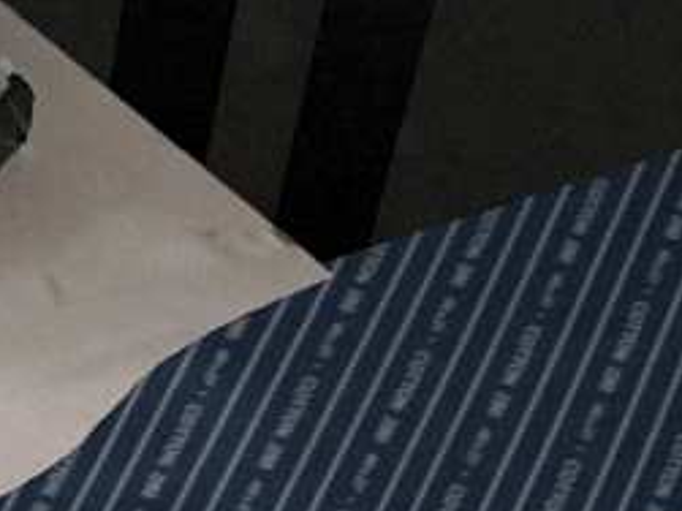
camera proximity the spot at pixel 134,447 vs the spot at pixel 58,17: The spot at pixel 134,447.
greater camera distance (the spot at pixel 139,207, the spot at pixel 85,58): The spot at pixel 85,58.
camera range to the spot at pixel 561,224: 145 cm.
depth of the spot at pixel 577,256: 144 cm.
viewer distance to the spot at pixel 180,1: 179 cm.
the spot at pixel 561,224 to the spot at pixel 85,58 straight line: 67 cm.
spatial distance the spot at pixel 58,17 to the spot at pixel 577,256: 70 cm.
